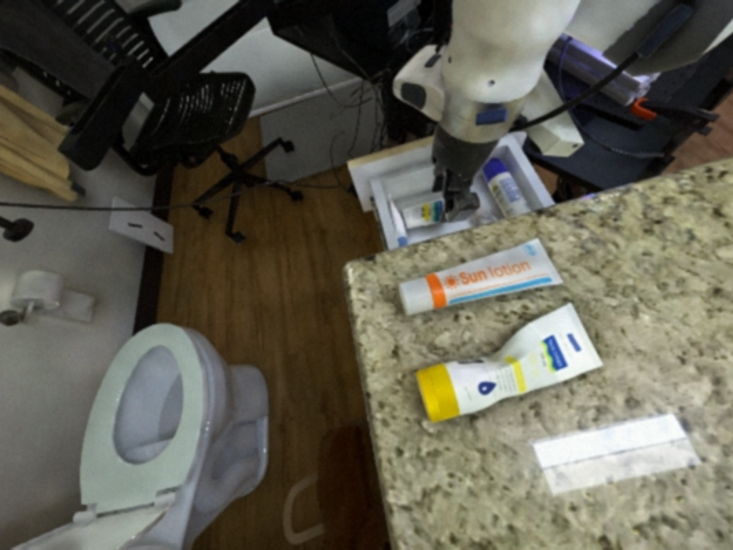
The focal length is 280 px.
how far away is the white lotion tube at (553,359) from the toilet seat at (156,475)
I need it in millimetres. Leave out the unit. 898
Distance from the spot at pixel (145,8) to the toilet paper at (40,288) in millimetres? Leave out the unit. 1036
How far back from the lens is the spot at pixel (378,514) in millimetres? Leave out the unit. 597
Compared to the toilet paper at (40,288), how much farther from the lens is the spot at pixel (129,22) in millimetres? Leave out the unit. 151
